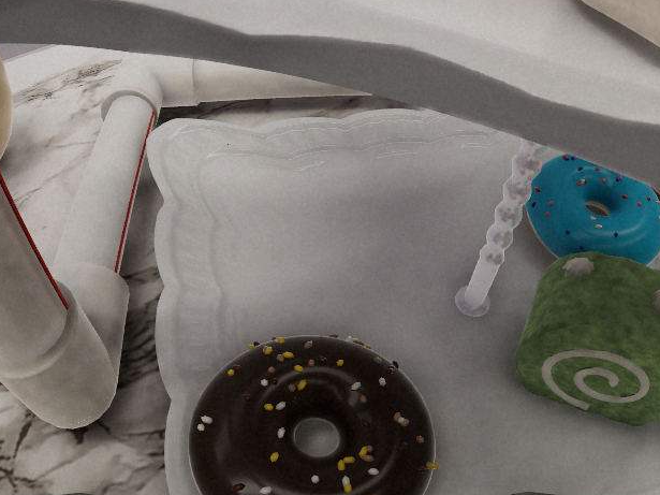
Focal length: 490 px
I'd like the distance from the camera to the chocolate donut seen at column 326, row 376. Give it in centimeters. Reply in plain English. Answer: The chocolate donut seen at column 326, row 376 sits about 13.4 centimetres away.
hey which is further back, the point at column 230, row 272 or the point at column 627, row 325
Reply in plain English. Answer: It's the point at column 230, row 272.
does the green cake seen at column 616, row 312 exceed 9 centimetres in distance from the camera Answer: Yes
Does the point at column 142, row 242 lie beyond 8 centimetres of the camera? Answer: Yes
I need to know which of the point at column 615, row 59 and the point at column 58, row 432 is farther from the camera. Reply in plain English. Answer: The point at column 58, row 432 sits farther back.
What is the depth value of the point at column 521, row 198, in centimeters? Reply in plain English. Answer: 13.9 centimetres, roughly.
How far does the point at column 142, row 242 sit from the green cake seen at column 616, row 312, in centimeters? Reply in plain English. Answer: Around 18.3 centimetres, point to point.
